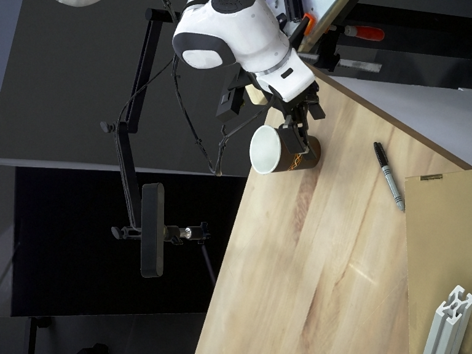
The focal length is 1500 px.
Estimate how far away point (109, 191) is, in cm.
403.8
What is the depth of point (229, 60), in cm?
240.2
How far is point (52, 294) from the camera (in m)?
3.933
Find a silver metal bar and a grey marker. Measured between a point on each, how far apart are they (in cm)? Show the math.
Silver metal bar: pixel (458, 316), depth ≈ 224.3 cm
Grey marker: pixel (389, 177), depth ≈ 255.9 cm
Offset across the image ≈ 22.0 cm
Depth offset = 255.9 - 224.3 = 31.6 cm
Distance = √(offset across the image² + depth offset²) = √(22.0² + 31.6²) = 38.5 cm
